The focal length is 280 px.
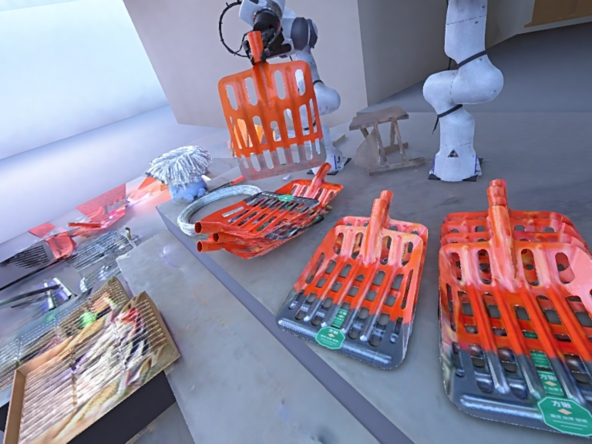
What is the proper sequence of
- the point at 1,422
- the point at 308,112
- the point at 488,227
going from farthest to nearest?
1. the point at 1,422
2. the point at 308,112
3. the point at 488,227

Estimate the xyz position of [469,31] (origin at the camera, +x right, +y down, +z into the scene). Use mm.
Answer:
(527, -579, 859)

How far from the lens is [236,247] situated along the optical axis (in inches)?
39.40

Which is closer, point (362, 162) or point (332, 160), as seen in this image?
point (362, 162)

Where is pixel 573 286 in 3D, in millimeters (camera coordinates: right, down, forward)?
(589, 138, 599)

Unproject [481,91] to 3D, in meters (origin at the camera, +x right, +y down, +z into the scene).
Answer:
(0.590, -0.414, 0.896)

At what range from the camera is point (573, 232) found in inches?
26.63

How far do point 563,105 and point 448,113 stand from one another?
0.993 metres

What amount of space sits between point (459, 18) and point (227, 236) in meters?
0.989

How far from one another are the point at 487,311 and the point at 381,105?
2120mm

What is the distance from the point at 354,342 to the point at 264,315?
322 millimetres

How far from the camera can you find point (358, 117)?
51.36 inches

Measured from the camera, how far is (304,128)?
136.7cm

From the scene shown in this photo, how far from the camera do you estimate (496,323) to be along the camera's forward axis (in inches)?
23.17

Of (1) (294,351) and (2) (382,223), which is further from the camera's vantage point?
(2) (382,223)

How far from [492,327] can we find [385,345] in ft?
0.728

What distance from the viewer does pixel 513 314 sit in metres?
0.590

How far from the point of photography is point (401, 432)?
1.588 feet

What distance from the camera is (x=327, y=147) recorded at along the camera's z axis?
4.595 feet

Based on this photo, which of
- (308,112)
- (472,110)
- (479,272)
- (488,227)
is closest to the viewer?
(479,272)

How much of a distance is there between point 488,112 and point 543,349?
62.12 inches

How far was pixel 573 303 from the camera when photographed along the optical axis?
590 mm

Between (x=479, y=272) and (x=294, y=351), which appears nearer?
(x=479, y=272)
